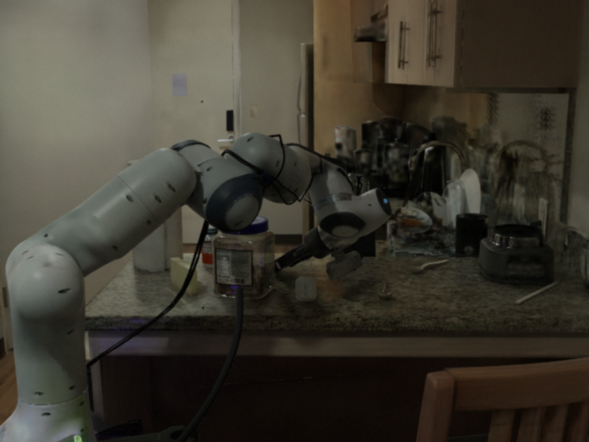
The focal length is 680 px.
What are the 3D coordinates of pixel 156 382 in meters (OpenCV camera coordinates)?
(-0.401, 0.468, 1.979)

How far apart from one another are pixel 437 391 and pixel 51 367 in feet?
1.956

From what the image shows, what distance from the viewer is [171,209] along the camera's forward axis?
3.709ft

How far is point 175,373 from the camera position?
6.468ft

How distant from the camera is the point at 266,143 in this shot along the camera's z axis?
4.068ft

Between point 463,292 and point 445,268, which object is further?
point 445,268

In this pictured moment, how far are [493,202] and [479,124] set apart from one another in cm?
37.4

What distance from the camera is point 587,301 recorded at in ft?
4.995

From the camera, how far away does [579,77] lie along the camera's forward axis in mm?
1767

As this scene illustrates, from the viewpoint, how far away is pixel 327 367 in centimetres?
195.8

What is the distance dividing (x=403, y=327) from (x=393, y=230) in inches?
39.64

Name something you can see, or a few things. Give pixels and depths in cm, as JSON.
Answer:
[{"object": "grey appliance", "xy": [521, 260], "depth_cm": 164.2}, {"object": "white pill box", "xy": [303, 284], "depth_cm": 148.7}]

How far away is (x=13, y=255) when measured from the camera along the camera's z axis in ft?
3.628

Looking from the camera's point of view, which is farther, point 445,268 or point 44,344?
point 445,268

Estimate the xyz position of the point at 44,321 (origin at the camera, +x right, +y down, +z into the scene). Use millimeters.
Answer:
(-366, 146, 997)

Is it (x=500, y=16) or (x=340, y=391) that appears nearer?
(x=500, y=16)

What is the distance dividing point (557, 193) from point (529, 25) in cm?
45.8

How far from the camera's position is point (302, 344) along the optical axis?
146.4cm
